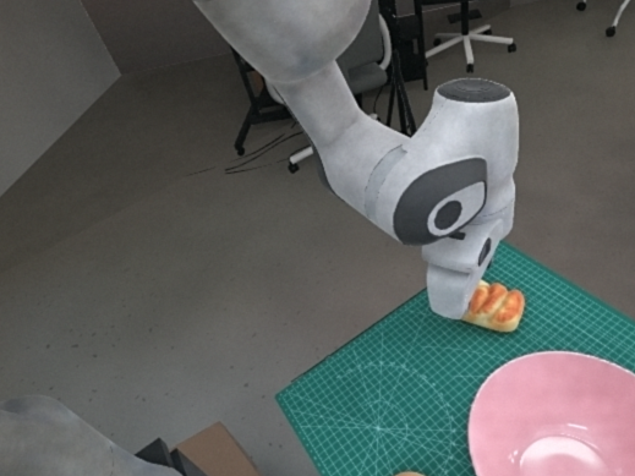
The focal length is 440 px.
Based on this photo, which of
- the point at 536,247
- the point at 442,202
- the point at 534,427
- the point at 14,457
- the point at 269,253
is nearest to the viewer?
the point at 14,457

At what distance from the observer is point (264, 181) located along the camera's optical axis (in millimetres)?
2496

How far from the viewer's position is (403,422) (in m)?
0.555

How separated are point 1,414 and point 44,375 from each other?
1.818 m

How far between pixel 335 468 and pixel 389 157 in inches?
14.99

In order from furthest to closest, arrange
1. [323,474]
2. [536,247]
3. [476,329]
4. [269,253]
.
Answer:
[269,253] → [536,247] → [476,329] → [323,474]

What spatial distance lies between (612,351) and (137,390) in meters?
1.579

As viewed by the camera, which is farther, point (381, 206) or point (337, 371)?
point (337, 371)

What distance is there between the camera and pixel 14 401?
14.77 inches

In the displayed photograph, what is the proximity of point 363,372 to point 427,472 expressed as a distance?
15.3 cm

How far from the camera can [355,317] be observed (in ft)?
5.421

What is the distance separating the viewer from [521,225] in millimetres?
1781

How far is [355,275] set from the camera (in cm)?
180.6

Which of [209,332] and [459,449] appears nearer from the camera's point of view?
[459,449]

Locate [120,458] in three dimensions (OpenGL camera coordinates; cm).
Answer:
(-19.0, -21.3, -43.3)

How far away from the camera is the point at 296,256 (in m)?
1.979

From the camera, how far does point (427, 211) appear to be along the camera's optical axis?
39.2cm

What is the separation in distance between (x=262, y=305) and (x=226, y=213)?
72.5cm

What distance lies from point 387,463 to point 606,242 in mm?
1507

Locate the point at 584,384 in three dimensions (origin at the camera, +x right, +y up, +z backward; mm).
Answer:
(298, -164, -479)

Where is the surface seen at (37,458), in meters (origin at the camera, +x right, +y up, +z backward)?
(-0.205, -0.162, -0.330)

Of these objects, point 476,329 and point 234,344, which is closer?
point 476,329

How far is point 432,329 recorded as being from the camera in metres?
0.642
